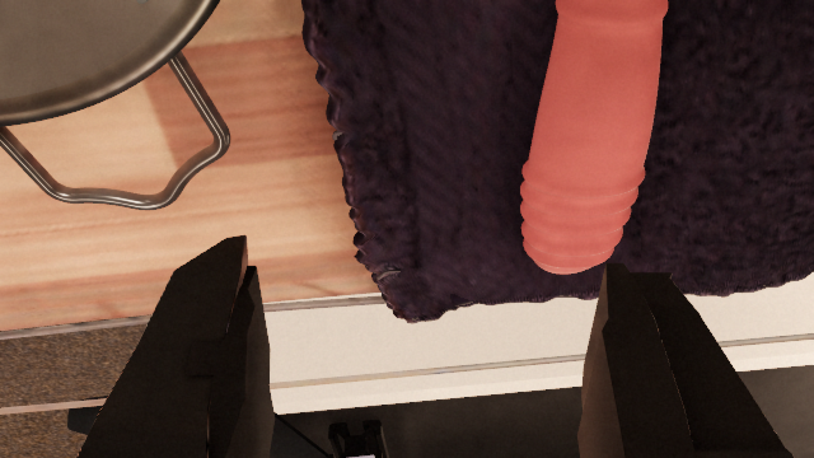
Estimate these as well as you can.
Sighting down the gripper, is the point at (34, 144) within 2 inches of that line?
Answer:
No.
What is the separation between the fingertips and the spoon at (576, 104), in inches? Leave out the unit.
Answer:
2.1
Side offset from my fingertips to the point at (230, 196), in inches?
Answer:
left 1.6
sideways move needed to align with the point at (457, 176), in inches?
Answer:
right 0.3
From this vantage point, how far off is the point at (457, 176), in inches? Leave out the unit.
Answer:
7.1
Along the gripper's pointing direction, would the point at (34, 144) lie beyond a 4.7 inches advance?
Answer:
No.
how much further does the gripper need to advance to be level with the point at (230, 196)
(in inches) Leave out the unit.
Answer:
2.5
